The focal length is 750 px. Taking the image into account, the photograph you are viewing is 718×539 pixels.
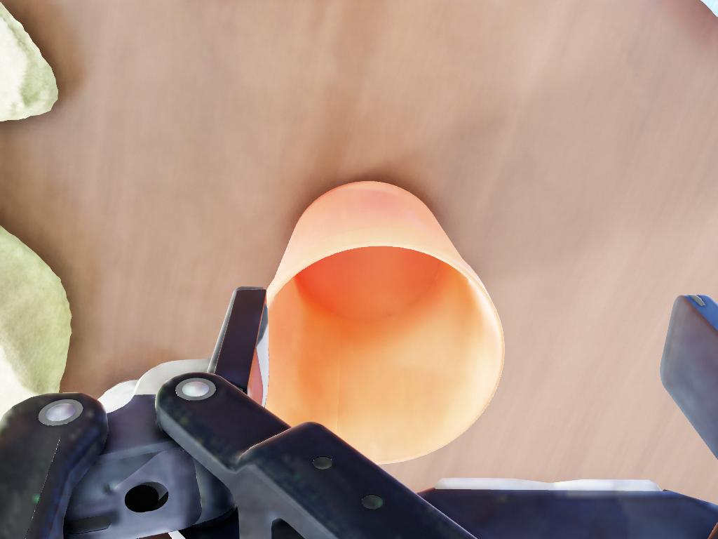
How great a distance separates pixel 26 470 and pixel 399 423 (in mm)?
170

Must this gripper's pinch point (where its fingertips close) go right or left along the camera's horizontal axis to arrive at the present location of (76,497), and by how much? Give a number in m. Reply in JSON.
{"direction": "left", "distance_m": 0.063}

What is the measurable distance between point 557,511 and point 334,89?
208 mm

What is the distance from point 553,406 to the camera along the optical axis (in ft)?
1.098

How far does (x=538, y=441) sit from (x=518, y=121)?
0.489 ft

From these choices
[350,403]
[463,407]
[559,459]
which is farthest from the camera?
[559,459]

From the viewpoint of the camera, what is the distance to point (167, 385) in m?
0.113

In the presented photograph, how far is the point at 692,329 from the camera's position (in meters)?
0.151

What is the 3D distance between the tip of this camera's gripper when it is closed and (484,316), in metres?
0.068

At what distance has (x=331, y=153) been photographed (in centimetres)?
28.5

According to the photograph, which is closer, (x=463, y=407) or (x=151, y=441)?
(x=151, y=441)

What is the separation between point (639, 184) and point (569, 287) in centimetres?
5.0

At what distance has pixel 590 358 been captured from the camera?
12.81 inches

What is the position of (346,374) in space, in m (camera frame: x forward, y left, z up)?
(0.277, 0.005, -0.039)

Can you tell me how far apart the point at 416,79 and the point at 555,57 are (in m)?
0.051

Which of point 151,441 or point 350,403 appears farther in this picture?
point 350,403

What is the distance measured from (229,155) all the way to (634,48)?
15.5 centimetres

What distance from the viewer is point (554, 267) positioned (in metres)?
0.307

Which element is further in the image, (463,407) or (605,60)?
(605,60)

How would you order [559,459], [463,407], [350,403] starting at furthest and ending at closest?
[559,459], [350,403], [463,407]

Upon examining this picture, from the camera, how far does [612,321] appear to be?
318 mm

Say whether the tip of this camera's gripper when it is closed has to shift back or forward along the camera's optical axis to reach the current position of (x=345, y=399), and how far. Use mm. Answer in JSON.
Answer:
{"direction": "forward", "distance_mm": 91}

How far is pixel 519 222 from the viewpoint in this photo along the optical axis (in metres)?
0.298

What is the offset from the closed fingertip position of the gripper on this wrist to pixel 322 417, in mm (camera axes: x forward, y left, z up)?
(78, 35, -42)

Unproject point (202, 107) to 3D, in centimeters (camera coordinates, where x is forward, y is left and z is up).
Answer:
(27.6, 5.8, 6.0)

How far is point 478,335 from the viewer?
24.7cm

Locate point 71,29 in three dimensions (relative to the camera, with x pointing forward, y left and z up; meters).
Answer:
(0.264, 0.102, 0.084)
